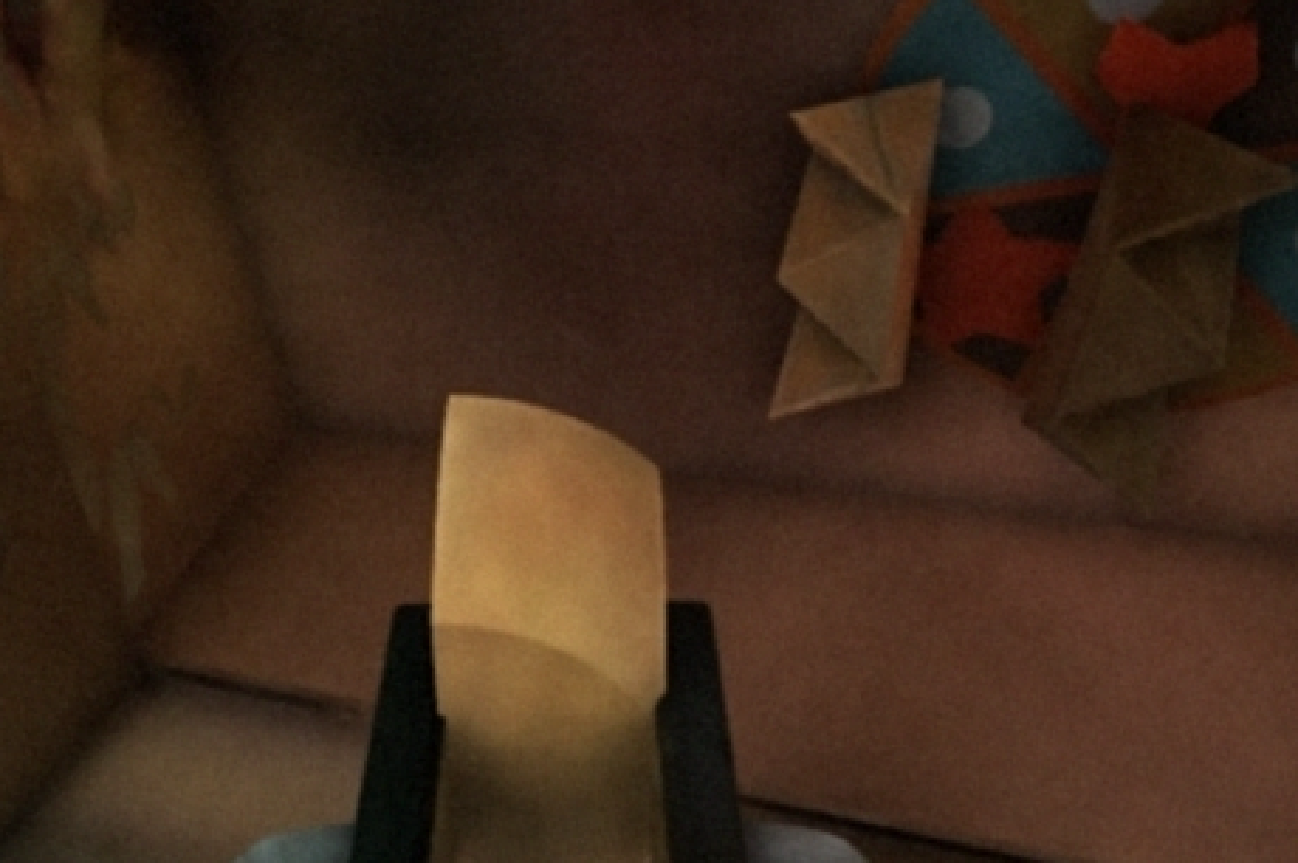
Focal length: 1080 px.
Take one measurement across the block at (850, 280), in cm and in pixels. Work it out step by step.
Physical size ≈ 5.5 cm
Edge pixels: (840, 400), (867, 96)
Size in the image = √((867 - 840)² + (400 - 96)²) = 305 px
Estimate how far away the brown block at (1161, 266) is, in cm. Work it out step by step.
Physical size ≈ 5.7 cm
Edge pixels: (1072, 462), (1220, 138)
Size in the image = √((1220 - 1072)² + (462 - 138)²) = 356 px
Distance from the camera = focal length · physical size / size in the image = 1080 · 5.7 / 356 = 17.3 cm
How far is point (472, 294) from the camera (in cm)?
24.0
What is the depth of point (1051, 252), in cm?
19.0
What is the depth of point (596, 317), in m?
0.232
